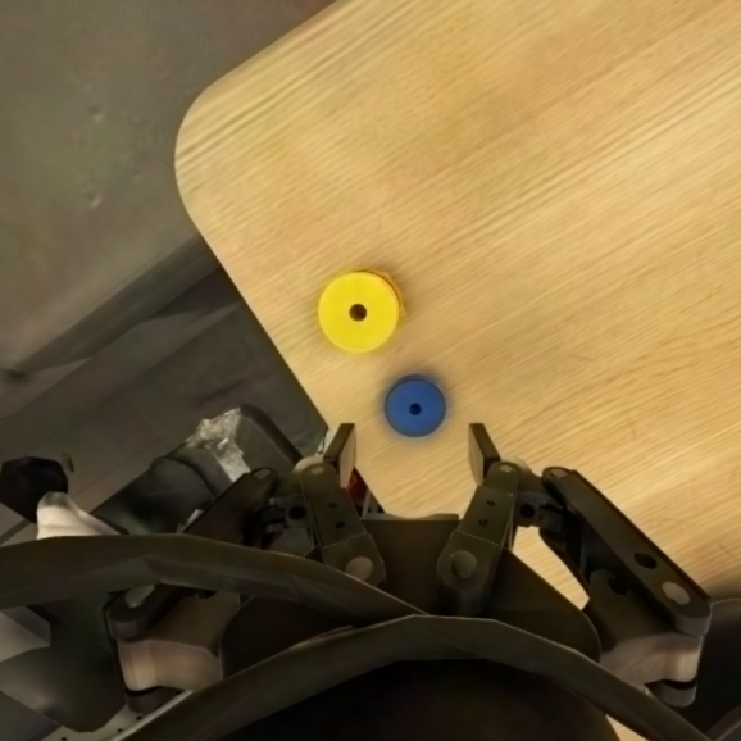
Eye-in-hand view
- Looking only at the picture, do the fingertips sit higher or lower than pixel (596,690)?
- Higher
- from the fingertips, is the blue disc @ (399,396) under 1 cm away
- No
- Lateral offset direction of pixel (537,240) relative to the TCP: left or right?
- Right
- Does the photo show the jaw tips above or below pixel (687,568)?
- Above
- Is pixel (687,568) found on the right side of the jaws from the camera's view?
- Yes
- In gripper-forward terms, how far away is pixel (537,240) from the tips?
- 34 mm
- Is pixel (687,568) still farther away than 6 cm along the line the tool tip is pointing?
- No
